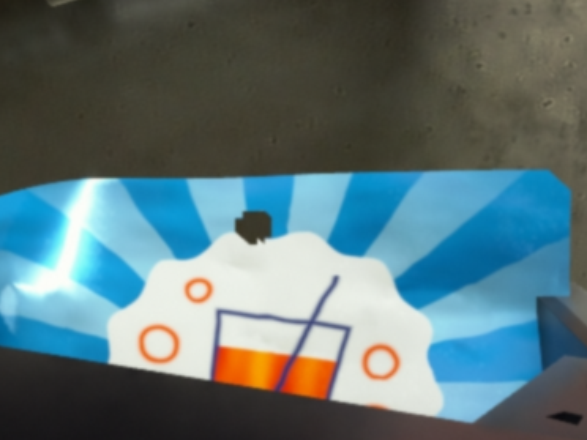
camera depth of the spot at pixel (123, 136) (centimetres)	34.5
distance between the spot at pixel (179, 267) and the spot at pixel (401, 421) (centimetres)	11.5
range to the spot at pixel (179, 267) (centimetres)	15.0
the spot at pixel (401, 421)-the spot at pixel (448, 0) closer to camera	spot at pixel (401, 421)
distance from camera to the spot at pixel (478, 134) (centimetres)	34.5
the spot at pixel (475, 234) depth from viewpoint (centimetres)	14.8
